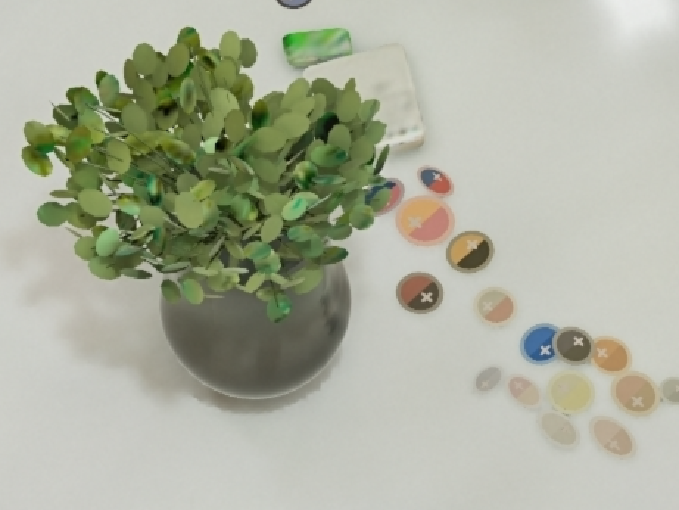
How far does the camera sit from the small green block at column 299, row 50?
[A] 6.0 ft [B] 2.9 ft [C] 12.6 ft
A
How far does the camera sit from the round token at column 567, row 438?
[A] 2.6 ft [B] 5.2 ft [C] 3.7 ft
B
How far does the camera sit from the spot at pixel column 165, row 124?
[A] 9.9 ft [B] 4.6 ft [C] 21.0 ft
B
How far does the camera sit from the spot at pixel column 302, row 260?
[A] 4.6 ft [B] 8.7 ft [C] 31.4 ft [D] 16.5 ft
A
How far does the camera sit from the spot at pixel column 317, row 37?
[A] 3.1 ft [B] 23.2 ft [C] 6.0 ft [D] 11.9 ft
C
